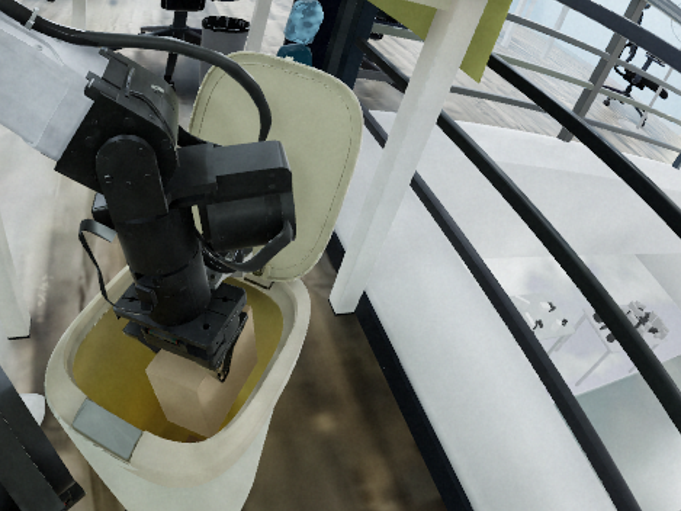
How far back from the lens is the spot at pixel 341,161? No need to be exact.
47 cm
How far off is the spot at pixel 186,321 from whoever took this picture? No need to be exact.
36 cm
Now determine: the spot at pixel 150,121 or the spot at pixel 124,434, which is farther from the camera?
the spot at pixel 124,434
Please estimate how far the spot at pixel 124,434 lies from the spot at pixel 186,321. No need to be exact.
12 cm
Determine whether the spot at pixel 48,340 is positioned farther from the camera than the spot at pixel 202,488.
yes
